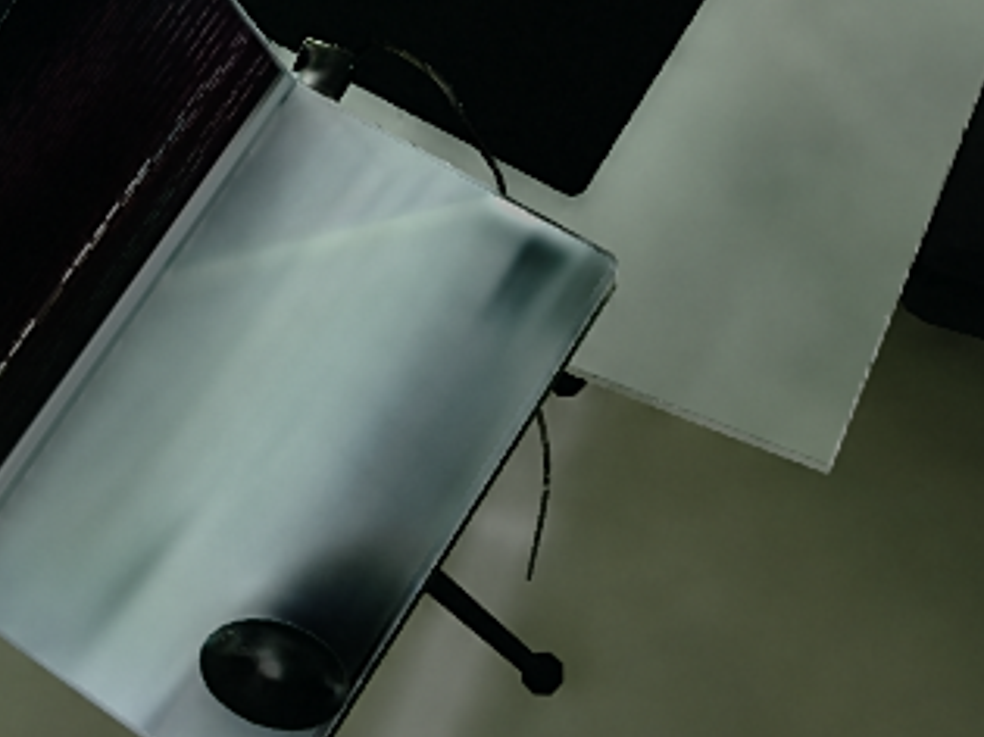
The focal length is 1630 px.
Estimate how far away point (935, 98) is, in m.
1.049
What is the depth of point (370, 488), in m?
0.890
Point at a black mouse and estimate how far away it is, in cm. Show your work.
Position in the image: (288, 697)
Endpoints: (199, 674), (346, 674)
Apparent size = 346 - 199 = 147 px
True size ≈ 7.6 cm
Depth = focal length · true size / apparent size = 1630 · 7.6 / 147 = 84.3 cm
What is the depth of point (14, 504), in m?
0.918
